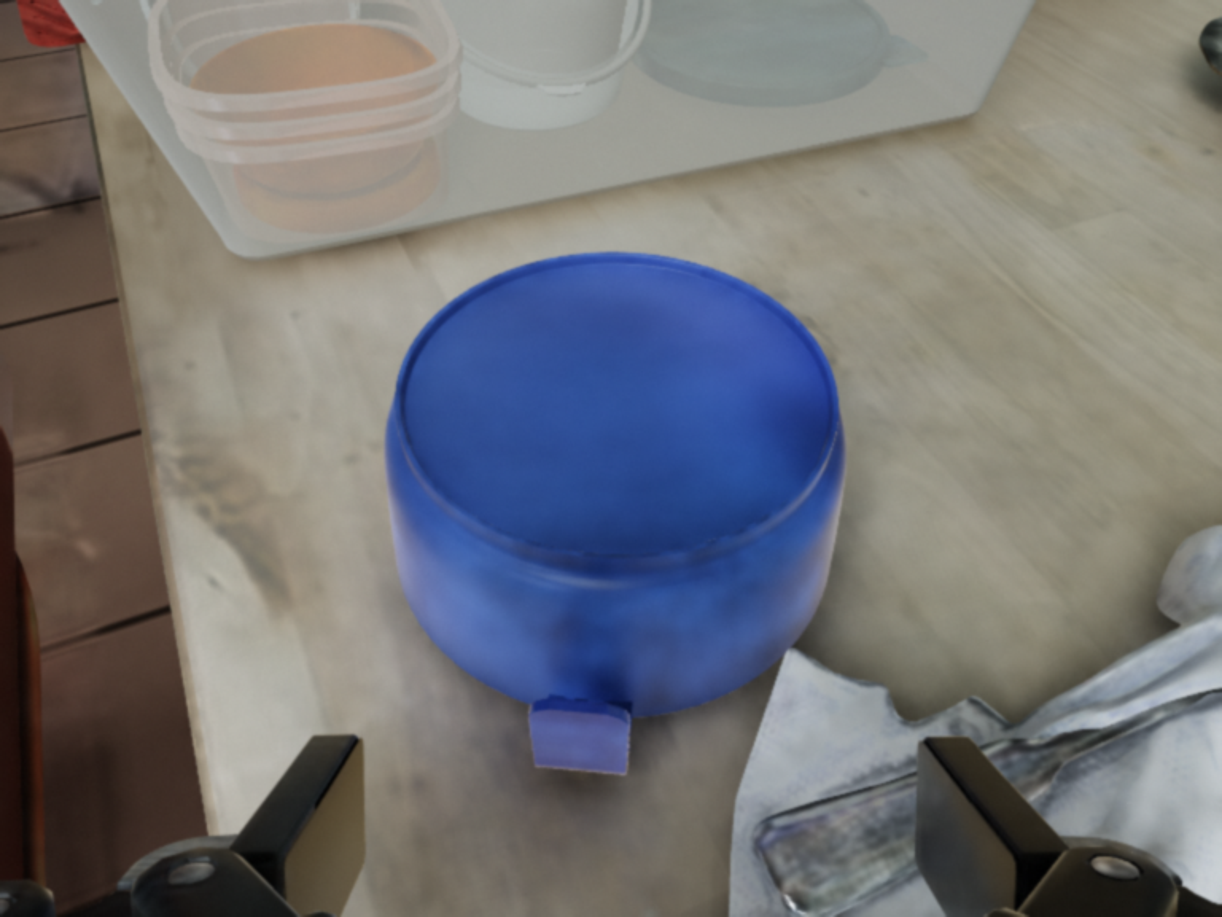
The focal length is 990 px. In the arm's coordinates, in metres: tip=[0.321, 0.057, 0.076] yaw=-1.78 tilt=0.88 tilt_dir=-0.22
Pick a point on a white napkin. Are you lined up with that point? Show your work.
White napkin: pixel (858, 723)
Spot straight below the gripper: (631, 844)
Offset right in the picture ≈ 0.046 m
Offset up in the picture ≈ 0.023 m
Picture right, in the arm's axes = (cos(yaw), sin(yaw)) = (cos(-1.78), sin(-1.78)) = (-0.208, -0.978)
Picture up, in the arm's axes = (-sin(yaw), cos(yaw)) = (0.978, -0.208)
Move = offset right × picture right + offset up × picture up = 0.046 × (-0.208, -0.978) + 0.023 × (0.978, -0.208) = (0.013, -0.050) m
Target = tip + move = (0.321, 0.057) + (0.013, -0.050) = (0.334, 0.007) m
Length of the move = √(0.013² + (-0.050)²) = 0.052 m
Lined up (within 0.02 m)? 0.052 ≥ 0.02, so no
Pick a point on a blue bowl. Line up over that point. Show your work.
Blue bowl: pixel (691, 540)
Spot straight below the gripper: (631, 844)
Offset right in the picture ≈ 0.010 m
Offset up in the picture ≈ 0.040 m
Picture right, in the arm's axes = (cos(yaw), sin(yaw)) = (cos(-1.78), sin(-1.78)) = (-0.208, -0.978)
Picture up, in the arm's axes = (-sin(yaw), cos(yaw)) = (0.978, -0.208)
Move = offset right × picture right + offset up × picture up = 0.010 × (-0.208, -0.978) + 0.040 × (0.978, -0.208) = (0.037, -0.018) m
Target = tip + move = (0.321, 0.057) + (0.037, -0.018) = (0.358, 0.039) m
Length of the move = √(0.037² + (-0.018)²) = 0.041 m
Lined up already (within 0.02 m)? 0.041 ≥ 0.02, so no
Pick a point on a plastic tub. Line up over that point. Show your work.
Plastic tub: pixel (366, 94)
Spot straight below the gripper: (631, 844)
Offset right in the picture ≈ -0.075 m
Offset up in the picture ≈ 0.192 m
Picture right, in the arm's axes = (cos(yaw), sin(yaw)) = (cos(-1.78), sin(-1.78)) = (-0.208, -0.978)
Picture up, in the arm's axes = (-sin(yaw), cos(yaw)) = (0.978, -0.208)
Move = offset right × picture right + offset up × picture up = -0.075 × (-0.208, -0.978) + 0.192 × (0.978, -0.208) = (0.203, 0.033) m
Target = tip + move = (0.321, 0.057) + (0.203, 0.033) = (0.524, 0.090) m
Length of the move = √(0.203² + 0.033²) = 0.206 m
Lined up already (within 0.02 m)? 0.206 ≥ 0.02, so no
